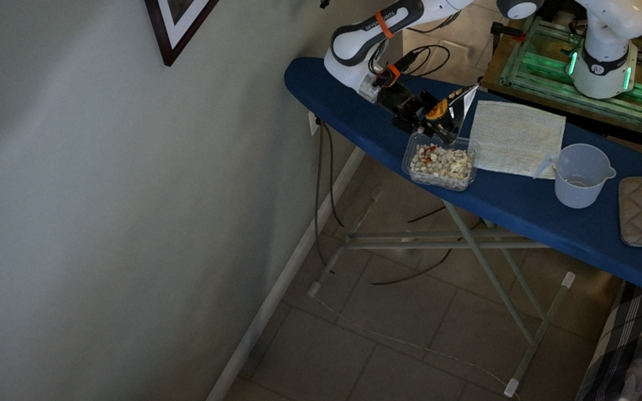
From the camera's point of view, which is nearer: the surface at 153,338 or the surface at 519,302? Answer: surface at 153,338
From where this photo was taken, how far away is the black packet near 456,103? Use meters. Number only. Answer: 2.53
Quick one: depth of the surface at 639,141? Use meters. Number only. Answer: 2.99
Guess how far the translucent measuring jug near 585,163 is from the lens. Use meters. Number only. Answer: 2.70
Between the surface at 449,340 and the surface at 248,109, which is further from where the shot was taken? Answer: surface at 449,340
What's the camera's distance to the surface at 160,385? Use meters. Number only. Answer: 2.98
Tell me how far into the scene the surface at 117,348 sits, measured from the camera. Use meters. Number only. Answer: 2.65
